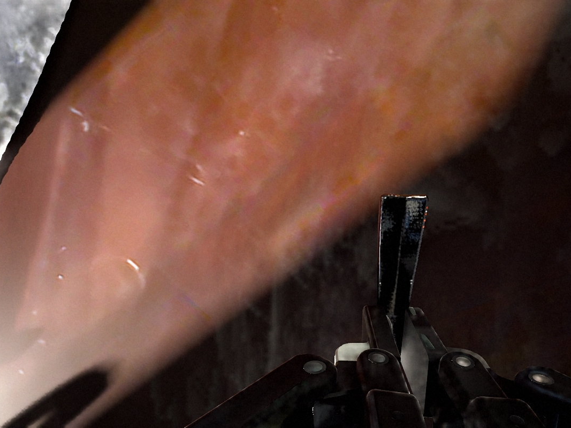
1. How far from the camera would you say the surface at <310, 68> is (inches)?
7.7 in
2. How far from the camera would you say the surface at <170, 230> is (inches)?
8.8 in
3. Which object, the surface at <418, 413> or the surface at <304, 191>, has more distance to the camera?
the surface at <304, 191>
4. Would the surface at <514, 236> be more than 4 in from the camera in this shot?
yes
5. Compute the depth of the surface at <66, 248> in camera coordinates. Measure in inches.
9.1 in
